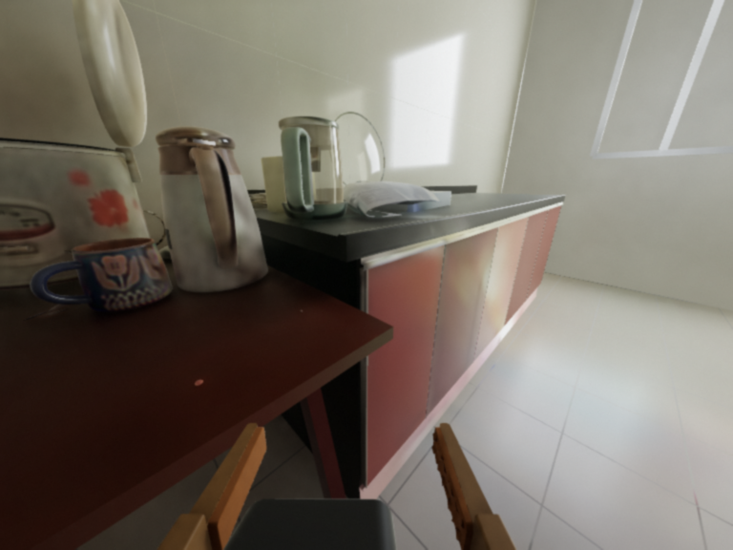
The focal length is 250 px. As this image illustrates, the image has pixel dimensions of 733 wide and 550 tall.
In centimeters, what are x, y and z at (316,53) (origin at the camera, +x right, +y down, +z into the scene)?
(-17.5, -77.2, 87.4)

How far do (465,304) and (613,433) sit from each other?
722 mm

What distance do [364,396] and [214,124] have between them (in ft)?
2.73

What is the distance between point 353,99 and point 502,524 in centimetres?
124.4

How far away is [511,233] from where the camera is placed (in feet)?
3.25

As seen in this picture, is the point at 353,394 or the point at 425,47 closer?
the point at 353,394

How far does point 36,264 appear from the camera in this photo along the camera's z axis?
14.94 inches

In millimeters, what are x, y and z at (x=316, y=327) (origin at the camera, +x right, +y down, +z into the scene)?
(-63, 66, 312)

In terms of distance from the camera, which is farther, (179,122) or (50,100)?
(179,122)

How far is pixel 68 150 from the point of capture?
0.38m

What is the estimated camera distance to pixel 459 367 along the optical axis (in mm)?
937

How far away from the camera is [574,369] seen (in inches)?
46.70

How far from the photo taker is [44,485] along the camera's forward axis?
0.15m

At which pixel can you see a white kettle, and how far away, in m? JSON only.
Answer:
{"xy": [198, 250], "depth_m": 0.386}

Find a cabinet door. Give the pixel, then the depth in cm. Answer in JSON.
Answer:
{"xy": [496, 312], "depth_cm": 113.9}

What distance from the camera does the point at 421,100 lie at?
132.6 cm

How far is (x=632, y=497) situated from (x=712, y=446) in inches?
17.23

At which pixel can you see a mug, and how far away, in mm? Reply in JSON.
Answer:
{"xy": [143, 280], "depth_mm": 355}

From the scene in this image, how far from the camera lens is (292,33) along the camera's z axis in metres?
0.80

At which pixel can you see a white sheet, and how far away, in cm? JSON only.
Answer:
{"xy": [358, 197], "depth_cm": 58.2}

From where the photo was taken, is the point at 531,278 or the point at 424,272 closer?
the point at 424,272
